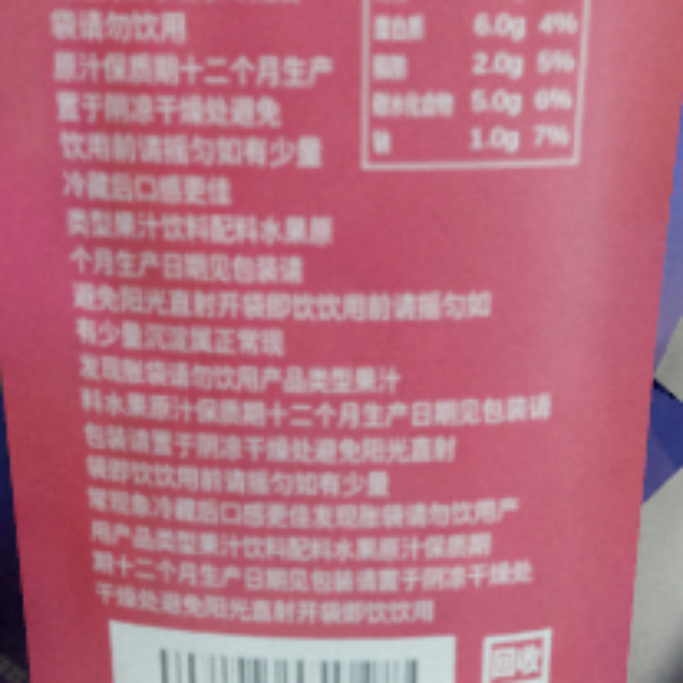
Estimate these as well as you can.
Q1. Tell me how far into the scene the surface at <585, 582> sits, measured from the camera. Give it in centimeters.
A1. Approx. 16.3 cm.

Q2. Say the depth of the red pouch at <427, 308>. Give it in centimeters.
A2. Approx. 15.0 cm.

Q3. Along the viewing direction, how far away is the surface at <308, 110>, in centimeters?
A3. Approx. 14.5 cm.

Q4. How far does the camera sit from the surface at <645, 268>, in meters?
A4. Approx. 0.153 m.

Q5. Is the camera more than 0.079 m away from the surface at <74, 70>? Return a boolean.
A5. True

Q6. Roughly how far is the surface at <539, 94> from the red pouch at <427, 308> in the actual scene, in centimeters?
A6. Approx. 2.2 cm.

